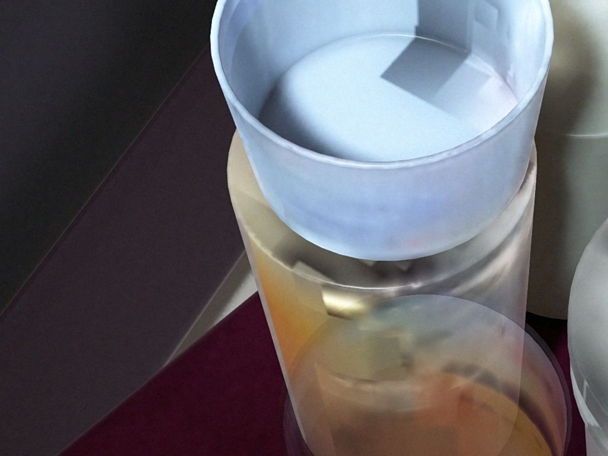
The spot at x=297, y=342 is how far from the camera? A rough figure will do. About 0.44 m
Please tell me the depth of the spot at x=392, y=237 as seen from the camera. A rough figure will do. About 0.39 m
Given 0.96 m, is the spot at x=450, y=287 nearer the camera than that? Yep
